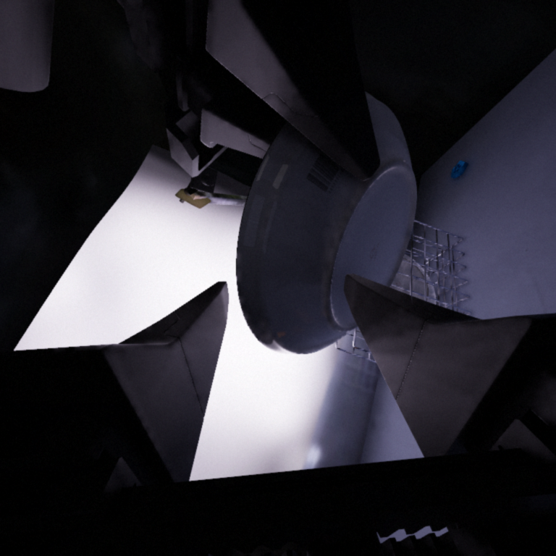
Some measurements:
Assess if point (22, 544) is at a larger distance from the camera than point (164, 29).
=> no
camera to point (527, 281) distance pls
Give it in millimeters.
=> about 273 mm
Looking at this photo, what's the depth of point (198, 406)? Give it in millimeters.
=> about 72 mm
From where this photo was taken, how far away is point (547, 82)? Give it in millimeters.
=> about 338 mm
